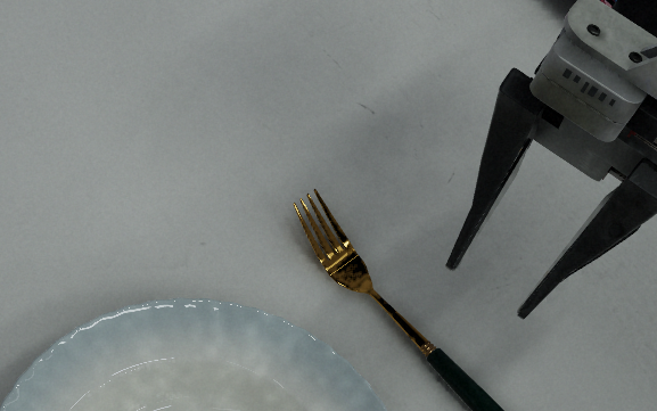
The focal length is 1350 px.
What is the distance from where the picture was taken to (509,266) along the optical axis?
2.661 ft

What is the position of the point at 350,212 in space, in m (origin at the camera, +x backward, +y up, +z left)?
(-0.803, -0.004, -0.013)

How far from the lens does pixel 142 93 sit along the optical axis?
0.813m

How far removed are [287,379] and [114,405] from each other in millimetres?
89

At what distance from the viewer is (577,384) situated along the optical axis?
2.550 feet

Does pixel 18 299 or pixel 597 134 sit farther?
pixel 18 299

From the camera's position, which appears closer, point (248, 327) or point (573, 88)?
point (573, 88)

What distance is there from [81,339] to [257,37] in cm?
27.0

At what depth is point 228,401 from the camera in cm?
70.3

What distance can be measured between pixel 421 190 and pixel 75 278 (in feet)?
0.725

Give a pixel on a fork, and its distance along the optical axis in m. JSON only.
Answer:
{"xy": [346, 276], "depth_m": 0.775}

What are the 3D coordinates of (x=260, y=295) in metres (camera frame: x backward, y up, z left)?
(-0.756, -0.050, 0.038)

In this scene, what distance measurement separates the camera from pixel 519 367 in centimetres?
77.4

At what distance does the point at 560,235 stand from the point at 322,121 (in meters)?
0.163

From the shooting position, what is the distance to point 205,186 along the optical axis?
2.584 feet

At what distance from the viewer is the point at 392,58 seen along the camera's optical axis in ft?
2.887

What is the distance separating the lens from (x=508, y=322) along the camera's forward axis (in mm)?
789

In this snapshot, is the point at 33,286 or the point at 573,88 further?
the point at 33,286
